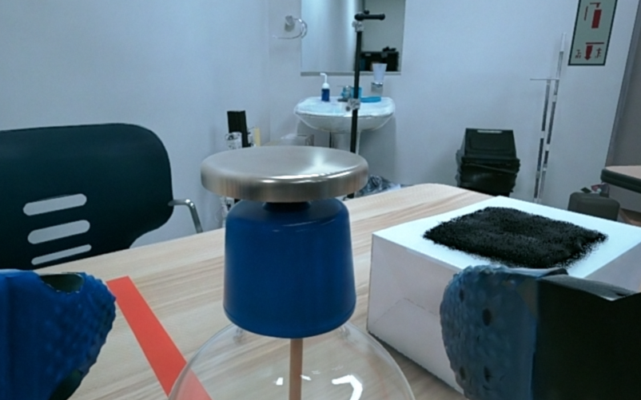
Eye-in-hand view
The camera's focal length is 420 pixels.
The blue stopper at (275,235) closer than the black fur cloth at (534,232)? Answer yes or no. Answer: Yes
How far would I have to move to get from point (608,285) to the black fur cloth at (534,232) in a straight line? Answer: 0.231 metres
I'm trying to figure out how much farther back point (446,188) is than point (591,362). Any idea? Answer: 0.637 metres
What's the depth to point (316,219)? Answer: 0.112 metres
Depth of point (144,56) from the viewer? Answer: 1.367 metres
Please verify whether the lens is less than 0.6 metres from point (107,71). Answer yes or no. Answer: No
